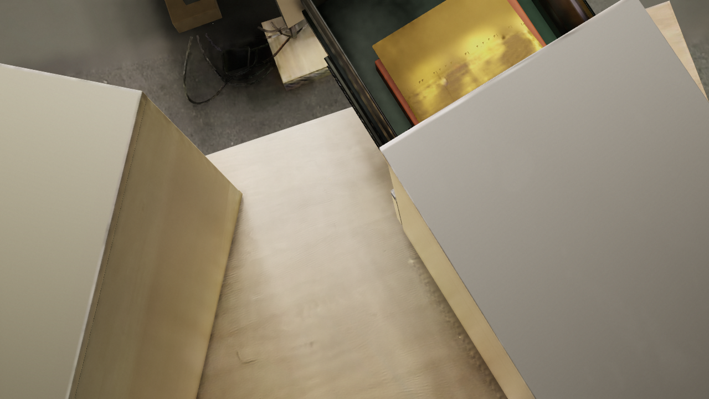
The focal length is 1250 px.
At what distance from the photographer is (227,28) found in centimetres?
324.4

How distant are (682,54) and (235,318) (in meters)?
0.934

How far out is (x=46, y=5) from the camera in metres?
3.288

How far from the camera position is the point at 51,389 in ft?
4.787

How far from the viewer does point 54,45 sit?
3.269 m

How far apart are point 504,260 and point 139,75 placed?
1901 mm

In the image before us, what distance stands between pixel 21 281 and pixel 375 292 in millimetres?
861

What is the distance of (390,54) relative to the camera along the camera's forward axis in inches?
72.80

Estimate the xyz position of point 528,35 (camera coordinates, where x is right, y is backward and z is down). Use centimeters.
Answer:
(25.6, -184.1, -24.1)

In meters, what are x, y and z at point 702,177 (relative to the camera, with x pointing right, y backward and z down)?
(0.428, -1.536, -0.027)

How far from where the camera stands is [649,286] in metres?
1.520

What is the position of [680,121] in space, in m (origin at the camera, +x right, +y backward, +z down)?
(0.405, -1.549, -0.097)

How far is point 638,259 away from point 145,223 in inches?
24.96

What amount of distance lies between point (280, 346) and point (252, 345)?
5.0 centimetres

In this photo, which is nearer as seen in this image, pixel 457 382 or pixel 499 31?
pixel 499 31

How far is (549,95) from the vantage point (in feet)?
5.136

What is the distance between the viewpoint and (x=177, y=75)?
3.234 metres

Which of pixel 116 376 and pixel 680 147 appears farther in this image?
pixel 116 376

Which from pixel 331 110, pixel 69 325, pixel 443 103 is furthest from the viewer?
pixel 331 110

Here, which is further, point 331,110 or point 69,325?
point 331,110

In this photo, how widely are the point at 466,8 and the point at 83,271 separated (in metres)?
0.716

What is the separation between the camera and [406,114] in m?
1.873

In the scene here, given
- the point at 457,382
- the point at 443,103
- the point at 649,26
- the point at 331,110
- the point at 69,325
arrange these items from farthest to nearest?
the point at 331,110
the point at 457,382
the point at 443,103
the point at 649,26
the point at 69,325
